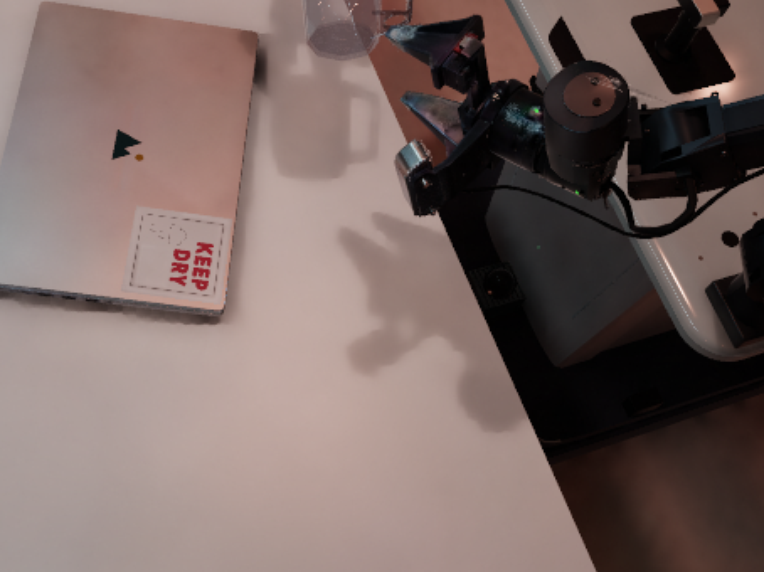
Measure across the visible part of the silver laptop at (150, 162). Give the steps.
Physical size: about 22.5 cm
Endpoints: (5, 143), (240, 175)
Size in the image = sqrt((240 - 5)^2 + (175 - 143)^2) = 237 px
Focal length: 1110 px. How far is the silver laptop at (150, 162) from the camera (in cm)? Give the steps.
Depth = focal length * physical size / size in the image = 1110 * 22.5 / 237 = 105.4 cm
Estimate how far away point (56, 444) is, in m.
0.962
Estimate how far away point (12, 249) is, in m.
1.013
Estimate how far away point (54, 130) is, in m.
1.074
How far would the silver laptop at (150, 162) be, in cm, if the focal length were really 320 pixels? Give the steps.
Depth = focal length * physical size / size in the image = 320 * 22.5 / 237 = 30.4 cm
